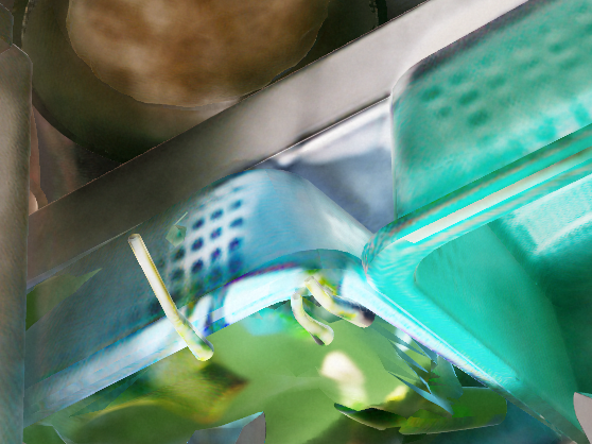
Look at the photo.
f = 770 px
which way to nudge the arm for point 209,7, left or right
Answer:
left
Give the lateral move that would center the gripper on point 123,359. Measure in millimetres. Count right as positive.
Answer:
-109
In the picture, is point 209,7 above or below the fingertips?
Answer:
Above
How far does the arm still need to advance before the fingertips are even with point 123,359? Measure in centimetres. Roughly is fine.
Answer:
6
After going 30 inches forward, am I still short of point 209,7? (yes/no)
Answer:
No
